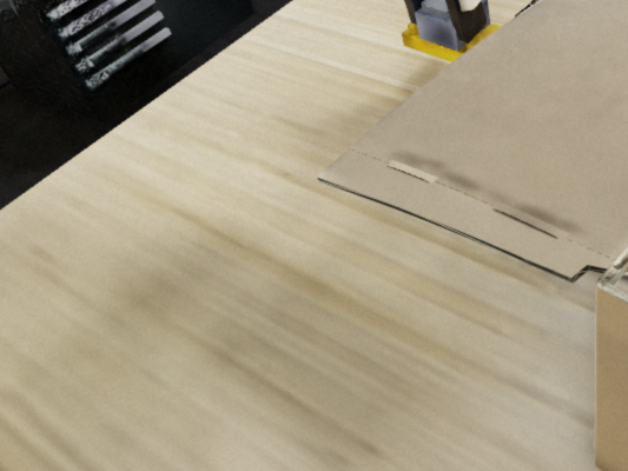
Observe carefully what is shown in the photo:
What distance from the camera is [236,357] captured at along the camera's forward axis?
36.3 centimetres

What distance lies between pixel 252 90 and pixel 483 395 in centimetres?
28.6

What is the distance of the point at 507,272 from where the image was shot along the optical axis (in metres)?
0.357

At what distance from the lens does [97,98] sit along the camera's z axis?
2111 mm

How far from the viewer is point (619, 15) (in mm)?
318

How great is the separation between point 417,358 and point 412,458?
0.156 ft

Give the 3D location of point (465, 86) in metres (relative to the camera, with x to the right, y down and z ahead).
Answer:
(0.064, -0.063, 0.312)

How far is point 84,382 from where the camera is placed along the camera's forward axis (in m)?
0.376

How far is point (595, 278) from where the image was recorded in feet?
1.120

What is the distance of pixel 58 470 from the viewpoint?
1.132 feet

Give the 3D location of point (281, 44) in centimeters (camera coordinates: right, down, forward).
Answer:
(-2.3, -14.0, 55.3)

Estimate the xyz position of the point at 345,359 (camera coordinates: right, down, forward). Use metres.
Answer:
(0.015, 0.056, 0.346)

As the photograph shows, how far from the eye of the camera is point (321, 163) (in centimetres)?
44.8

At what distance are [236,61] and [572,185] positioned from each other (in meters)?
0.352

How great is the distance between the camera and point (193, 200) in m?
0.451
